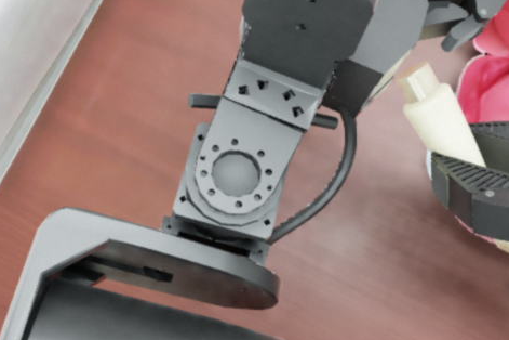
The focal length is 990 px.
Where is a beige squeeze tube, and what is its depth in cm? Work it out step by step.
Location: (437, 123)
Opposite edges: (425, 146), (467, 122)
Size in pixels = sqrt((467 - 425)^2 + (146 - 122)^2) = 48 px
Physical size: about 2.8 cm
Distance = focal length * physical size / size in pixels = 990 * 2.8 / 48 = 57.8 cm
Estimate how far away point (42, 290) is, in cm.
40.4
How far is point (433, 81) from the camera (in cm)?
57.7
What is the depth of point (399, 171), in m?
0.761
